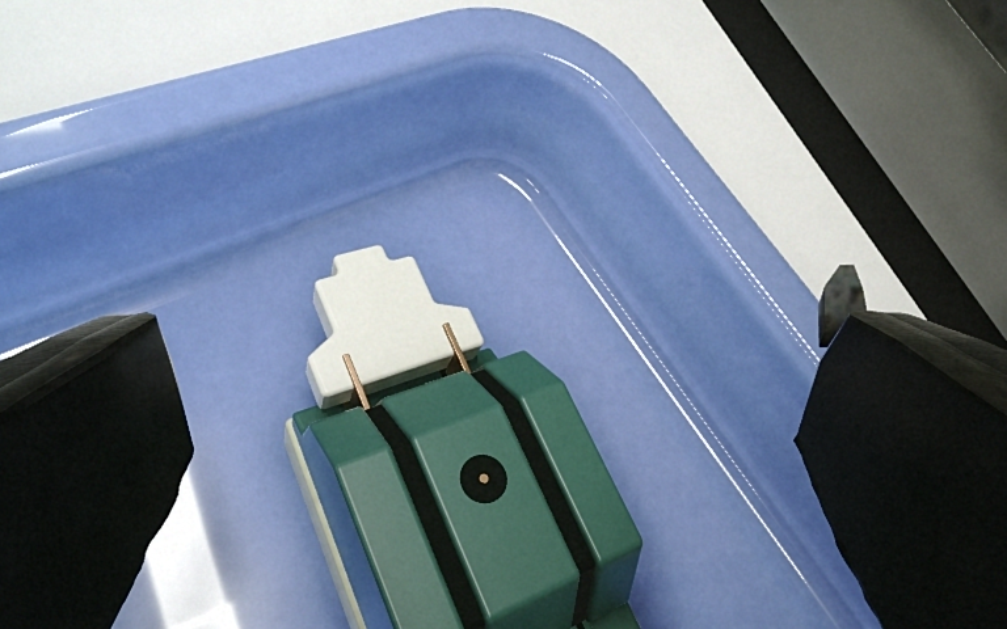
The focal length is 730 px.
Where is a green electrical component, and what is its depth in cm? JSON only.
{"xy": [466, 524], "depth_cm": 10.9}
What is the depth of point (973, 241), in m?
0.219
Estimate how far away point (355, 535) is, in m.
0.106
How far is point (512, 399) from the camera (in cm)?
12.2
